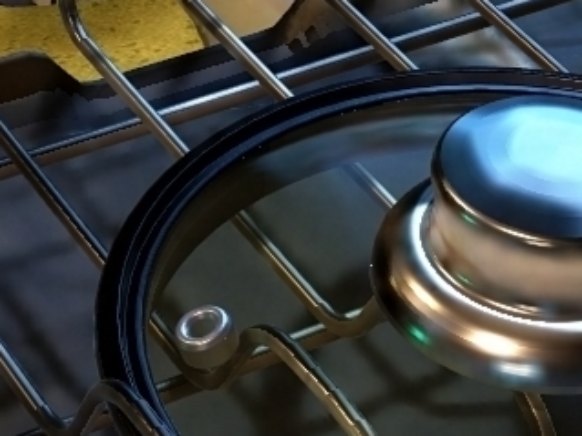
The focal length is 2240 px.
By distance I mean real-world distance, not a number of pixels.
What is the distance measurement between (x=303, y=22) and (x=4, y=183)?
3.83 inches

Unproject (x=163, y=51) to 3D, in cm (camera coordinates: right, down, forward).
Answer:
(-3.9, -5.1, 69.1)

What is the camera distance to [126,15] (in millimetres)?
706

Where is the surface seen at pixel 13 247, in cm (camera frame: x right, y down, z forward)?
(-6.3, 0.7, 51.2)

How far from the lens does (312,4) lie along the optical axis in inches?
22.89

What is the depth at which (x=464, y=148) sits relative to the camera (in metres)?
0.38

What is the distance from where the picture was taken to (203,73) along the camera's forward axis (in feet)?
1.88

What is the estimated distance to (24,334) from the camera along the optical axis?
49.0 cm

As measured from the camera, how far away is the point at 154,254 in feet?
1.34

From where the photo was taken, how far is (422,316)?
374 millimetres

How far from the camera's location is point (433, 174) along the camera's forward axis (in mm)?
375

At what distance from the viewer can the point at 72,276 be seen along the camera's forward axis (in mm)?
506

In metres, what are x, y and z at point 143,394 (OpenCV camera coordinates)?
(-0.025, 0.030, 0.379)

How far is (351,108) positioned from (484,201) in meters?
0.08
